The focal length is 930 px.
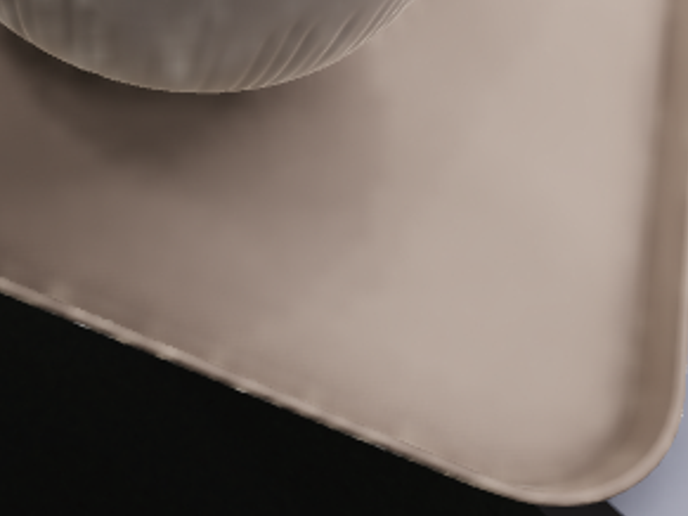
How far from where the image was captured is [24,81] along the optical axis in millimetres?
191

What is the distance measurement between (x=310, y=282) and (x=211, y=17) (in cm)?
6.4

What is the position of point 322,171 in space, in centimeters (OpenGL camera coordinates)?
(-0.5, 1.9, -20.4)

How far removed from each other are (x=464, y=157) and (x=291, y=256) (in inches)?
2.06

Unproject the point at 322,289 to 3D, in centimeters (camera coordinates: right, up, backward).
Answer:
(-0.5, -0.6, -18.9)

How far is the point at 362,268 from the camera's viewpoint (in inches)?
7.67

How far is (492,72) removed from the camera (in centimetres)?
23.5

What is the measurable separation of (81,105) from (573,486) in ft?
0.403

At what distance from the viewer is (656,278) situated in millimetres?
211

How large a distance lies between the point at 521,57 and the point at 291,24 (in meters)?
0.105

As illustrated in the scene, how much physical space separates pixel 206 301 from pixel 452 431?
53 mm

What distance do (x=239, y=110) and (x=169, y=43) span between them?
56 millimetres

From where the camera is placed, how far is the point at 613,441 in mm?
191

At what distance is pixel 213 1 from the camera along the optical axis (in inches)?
5.53

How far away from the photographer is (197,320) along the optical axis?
0.581 ft

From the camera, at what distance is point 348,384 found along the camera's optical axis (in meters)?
0.181

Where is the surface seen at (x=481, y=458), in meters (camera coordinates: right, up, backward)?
(0.026, -0.038, -0.183)

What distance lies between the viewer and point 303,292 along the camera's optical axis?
0.616 feet
